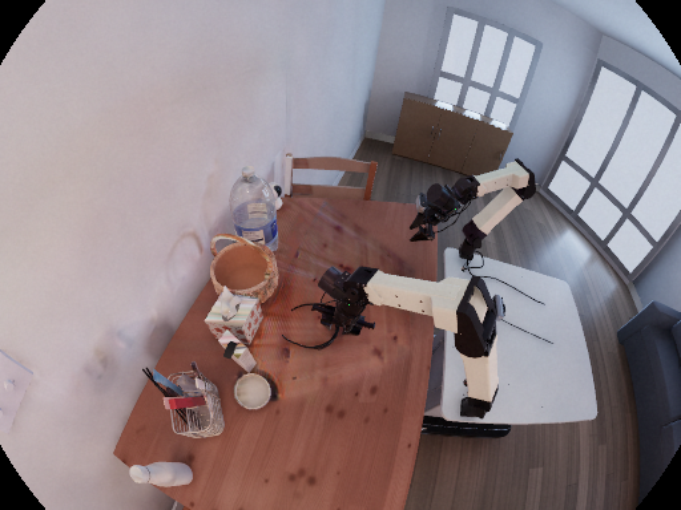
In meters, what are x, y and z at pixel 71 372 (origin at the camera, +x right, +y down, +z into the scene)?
(-0.568, 0.248, 0.320)

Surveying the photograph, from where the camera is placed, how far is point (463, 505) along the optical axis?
870mm

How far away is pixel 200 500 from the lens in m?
0.393

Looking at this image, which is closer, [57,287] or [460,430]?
[57,287]

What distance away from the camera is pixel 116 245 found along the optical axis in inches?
17.17

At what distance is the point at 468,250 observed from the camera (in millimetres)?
951

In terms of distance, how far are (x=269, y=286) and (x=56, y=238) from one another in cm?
57.7

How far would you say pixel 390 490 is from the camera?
0.472 meters

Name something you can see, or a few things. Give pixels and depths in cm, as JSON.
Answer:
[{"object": "chair", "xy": [345, 194], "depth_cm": 125.7}, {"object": "round dish", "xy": [257, 392], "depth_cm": 61.9}, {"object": "white carton", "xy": [249, 363], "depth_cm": 63.3}, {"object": "white bottle", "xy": [173, 470], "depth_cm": 36.4}, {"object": "brown wicker basket", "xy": [258, 262], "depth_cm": 88.8}, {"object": "large clear water bottle", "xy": [253, 206], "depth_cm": 75.1}]

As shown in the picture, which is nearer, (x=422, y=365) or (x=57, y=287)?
(x=57, y=287)

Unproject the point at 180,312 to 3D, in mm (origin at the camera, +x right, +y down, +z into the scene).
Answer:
(-503, 182, 728)

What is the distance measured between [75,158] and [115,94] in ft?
0.461

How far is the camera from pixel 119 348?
0.475m

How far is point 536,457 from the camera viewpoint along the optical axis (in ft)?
3.304

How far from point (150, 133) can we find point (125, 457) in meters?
0.831

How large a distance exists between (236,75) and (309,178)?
1.072m

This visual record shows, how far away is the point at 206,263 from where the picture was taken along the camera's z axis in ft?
2.719

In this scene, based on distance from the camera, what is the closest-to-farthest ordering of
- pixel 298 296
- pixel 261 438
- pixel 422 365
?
pixel 261 438
pixel 422 365
pixel 298 296
